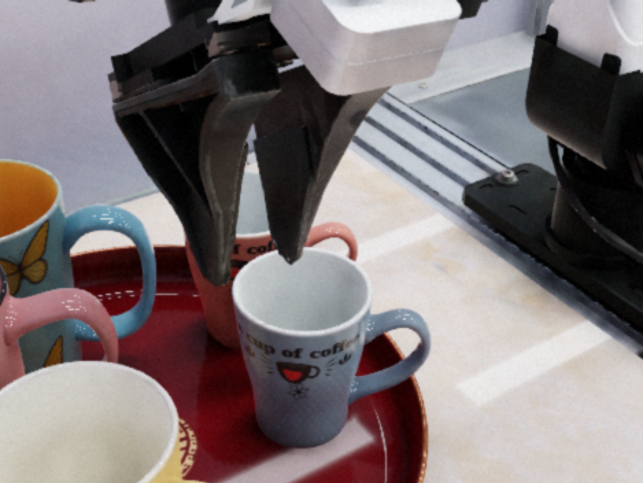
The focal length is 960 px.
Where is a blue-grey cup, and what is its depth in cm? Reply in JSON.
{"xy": [296, 372], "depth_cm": 45.9}
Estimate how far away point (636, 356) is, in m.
0.57
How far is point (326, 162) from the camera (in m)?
0.38
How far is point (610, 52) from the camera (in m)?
0.51
